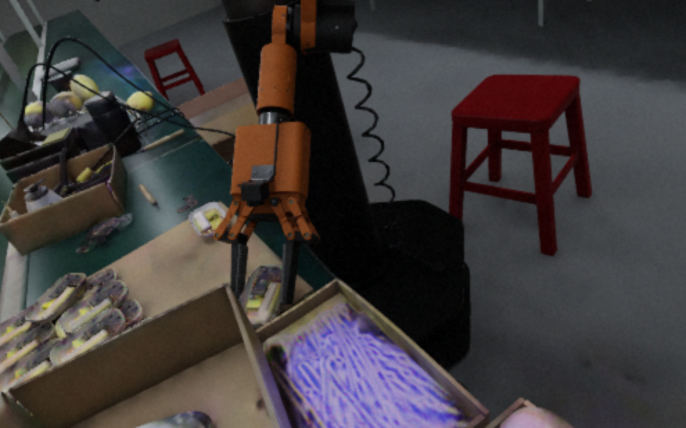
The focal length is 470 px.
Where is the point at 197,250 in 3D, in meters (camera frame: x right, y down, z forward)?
(-0.209, 0.051, 0.653)

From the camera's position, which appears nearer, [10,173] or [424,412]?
[424,412]

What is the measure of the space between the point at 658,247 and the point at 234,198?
1379 millimetres

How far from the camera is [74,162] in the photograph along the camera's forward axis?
2.995ft

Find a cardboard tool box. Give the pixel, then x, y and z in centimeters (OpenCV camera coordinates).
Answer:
(25, 237), at (-54.7, 4.0, 76.4)

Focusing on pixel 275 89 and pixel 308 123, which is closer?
pixel 275 89

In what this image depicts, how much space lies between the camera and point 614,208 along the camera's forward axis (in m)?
1.594

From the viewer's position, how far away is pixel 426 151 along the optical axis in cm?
217.8

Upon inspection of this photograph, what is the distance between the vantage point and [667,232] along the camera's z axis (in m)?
1.462

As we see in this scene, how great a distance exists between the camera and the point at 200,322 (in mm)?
381

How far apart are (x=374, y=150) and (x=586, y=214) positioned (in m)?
1.011

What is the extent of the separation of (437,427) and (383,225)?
2.785 feet

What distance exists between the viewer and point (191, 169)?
2.911 feet

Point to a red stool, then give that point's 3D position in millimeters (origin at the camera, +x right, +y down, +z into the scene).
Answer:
(557, 93), at (611, -346, 1379)

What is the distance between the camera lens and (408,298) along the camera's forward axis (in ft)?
3.137

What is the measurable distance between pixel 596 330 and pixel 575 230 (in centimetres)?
40.1

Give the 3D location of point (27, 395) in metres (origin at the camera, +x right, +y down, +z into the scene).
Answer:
(-0.247, 0.142, 0.348)

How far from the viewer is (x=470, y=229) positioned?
168.0 centimetres

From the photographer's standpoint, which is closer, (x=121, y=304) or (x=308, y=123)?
(x=121, y=304)
